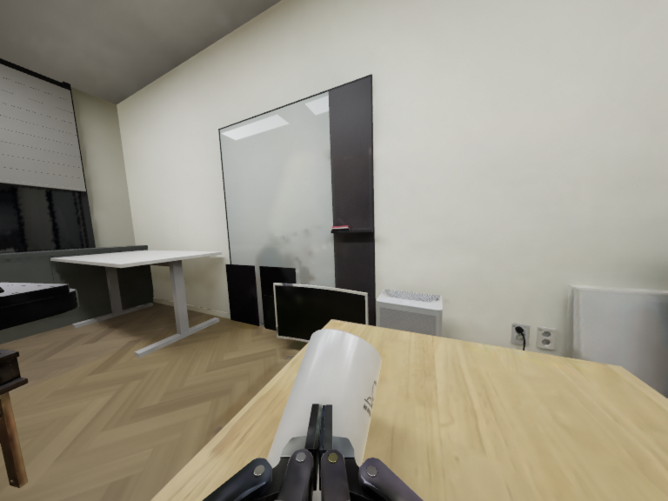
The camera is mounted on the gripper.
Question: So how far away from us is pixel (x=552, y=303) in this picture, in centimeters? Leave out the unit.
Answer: 106.0

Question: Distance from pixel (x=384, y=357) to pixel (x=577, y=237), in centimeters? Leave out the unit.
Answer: 131.5

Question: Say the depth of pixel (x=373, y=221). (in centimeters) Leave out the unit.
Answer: 138.9

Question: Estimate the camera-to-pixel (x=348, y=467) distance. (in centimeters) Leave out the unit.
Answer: 10.0

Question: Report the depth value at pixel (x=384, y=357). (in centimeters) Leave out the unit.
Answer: 36.2

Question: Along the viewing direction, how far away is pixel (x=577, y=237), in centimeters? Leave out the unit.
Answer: 99.6

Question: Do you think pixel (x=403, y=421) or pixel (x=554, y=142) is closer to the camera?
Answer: pixel (x=403, y=421)

